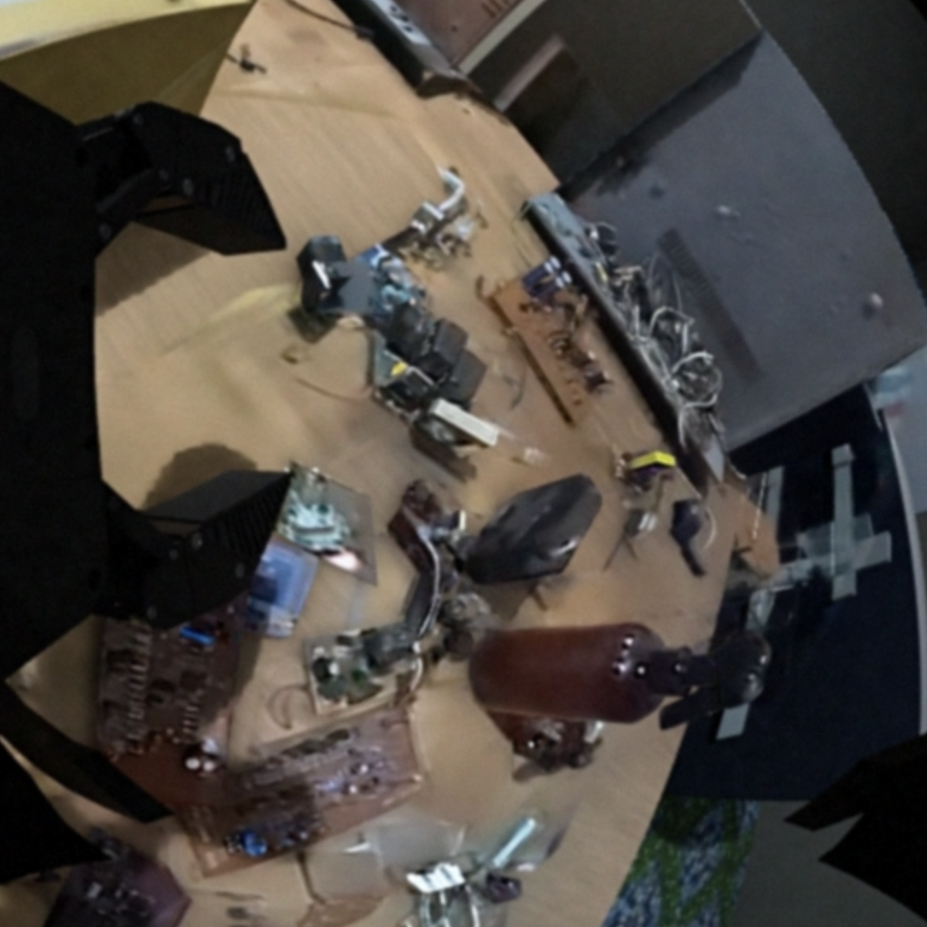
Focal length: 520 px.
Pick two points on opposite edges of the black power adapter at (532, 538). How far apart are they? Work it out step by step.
Physical size ≈ 10.1 cm
Edge pixels: (489, 584), (589, 479)
Size in the image = √((589 - 489)² + (584 - 479)²) = 145 px
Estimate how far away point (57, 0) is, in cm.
12.0
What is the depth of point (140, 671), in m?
0.194
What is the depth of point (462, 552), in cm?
34.8
